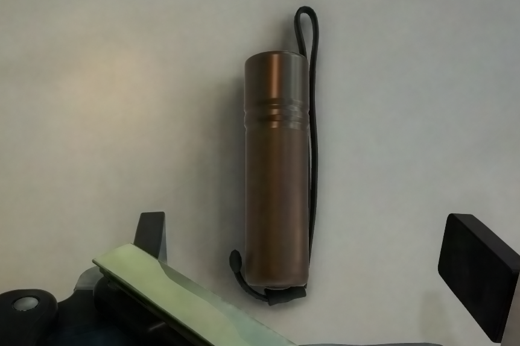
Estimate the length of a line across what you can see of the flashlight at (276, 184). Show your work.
Real size: about 10.0 cm
Edge pixels: (267, 303), (287, 50)
Apparent size = sqrt((287 - 267)^2 + (303 - 50)^2) = 254 px
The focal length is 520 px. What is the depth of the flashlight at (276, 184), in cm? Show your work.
Distance = focal length * real size / apparent size = 520 * 10.0 / 254 = 20.5 cm
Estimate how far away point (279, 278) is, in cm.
19.3
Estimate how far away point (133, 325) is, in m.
0.100
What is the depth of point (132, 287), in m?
0.099
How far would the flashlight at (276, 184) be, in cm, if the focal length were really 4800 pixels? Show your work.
Distance = focal length * real size / apparent size = 4800 * 10.0 / 254 = 189.0 cm
